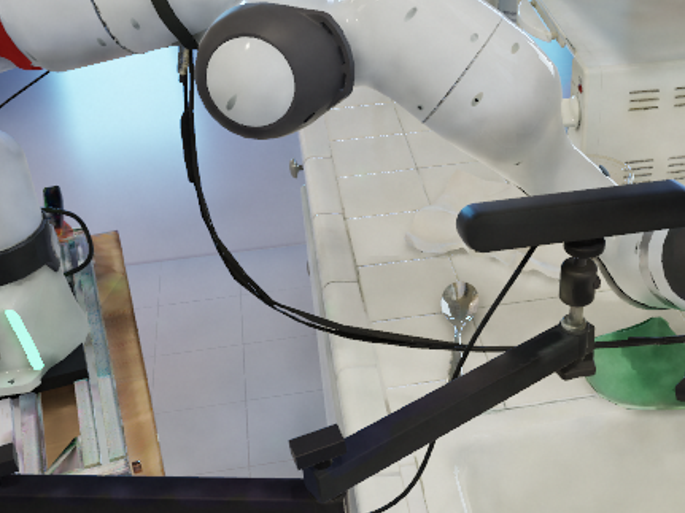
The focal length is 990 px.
Report the depth value at the surface at [5, 243]. 0.978 m
What's the length of the vector from the surface at [185, 18] to the surface at [682, 408]? 0.569 m
Let me check the distance from the surface at [5, 243] to the surface at [310, 366]. 1.531 m
Estimate how far from the lens the surface at [248, 340] is. 2.571 m
From where this photo was taken, how far away is the surface at [185, 18]? 0.814 m
Tell me how far it is between the surface at [189, 440] and the surface at [248, 340]. 0.371 m
